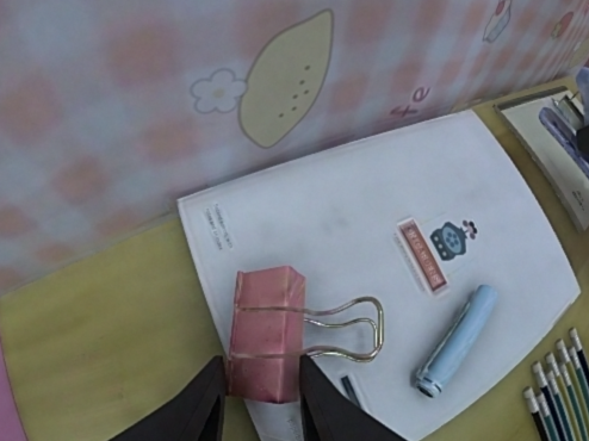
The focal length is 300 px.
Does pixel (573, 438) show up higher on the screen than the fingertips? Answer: No.
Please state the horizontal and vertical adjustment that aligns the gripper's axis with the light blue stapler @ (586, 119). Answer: 215 millimetres to the right, 114 millimetres up.
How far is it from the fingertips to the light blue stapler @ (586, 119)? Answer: 247 millimetres.
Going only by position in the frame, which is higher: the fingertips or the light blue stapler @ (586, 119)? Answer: The light blue stapler @ (586, 119).
